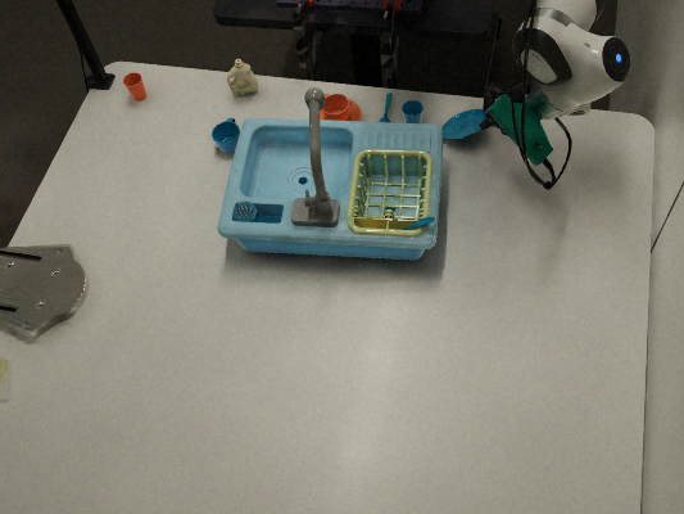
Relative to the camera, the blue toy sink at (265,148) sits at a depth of 147 cm.
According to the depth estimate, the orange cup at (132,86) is 159 cm from the camera.
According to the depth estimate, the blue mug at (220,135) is 154 cm from the camera.
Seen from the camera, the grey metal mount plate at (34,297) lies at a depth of 137 cm.
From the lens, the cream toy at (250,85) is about 158 cm away.
